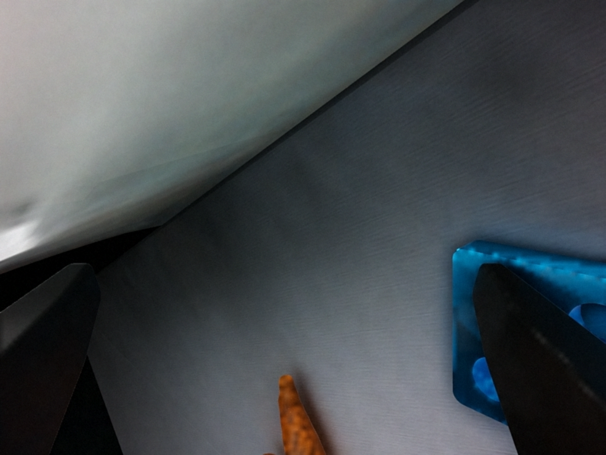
The gap from the gripper tips to the point at (x=566, y=163) is around 6.4cm.
Aligning the TCP with the point at (x=205, y=319) requires a shift to the left.
Horizontally, the point at (x=168, y=266) is offset from the gripper to the left.
In the gripper's forward direction, the gap from the tips to the point at (x=205, y=319) measures 9.5cm.
Counting only the direction the gripper points, the point at (x=168, y=266) is ahead of the jaw tips by 12.6cm.
